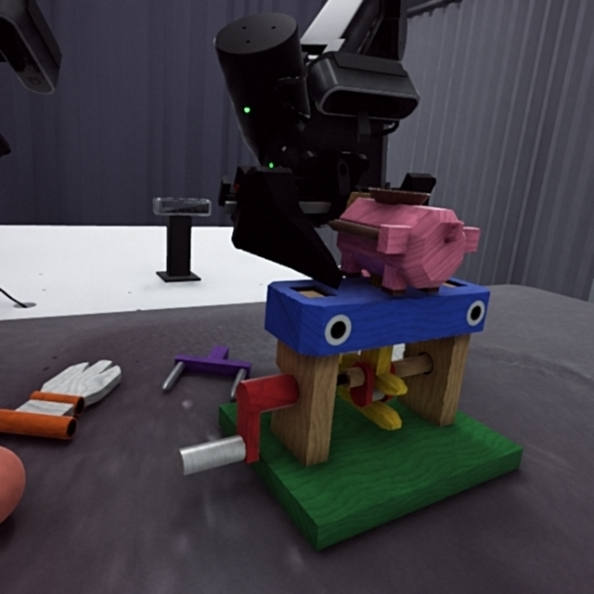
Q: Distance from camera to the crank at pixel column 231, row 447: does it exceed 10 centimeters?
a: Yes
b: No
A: a
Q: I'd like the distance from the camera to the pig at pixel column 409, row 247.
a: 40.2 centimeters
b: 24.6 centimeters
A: b
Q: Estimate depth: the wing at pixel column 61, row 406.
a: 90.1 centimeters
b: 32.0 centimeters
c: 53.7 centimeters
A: b
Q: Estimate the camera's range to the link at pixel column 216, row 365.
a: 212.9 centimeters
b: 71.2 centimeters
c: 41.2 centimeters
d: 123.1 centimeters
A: c
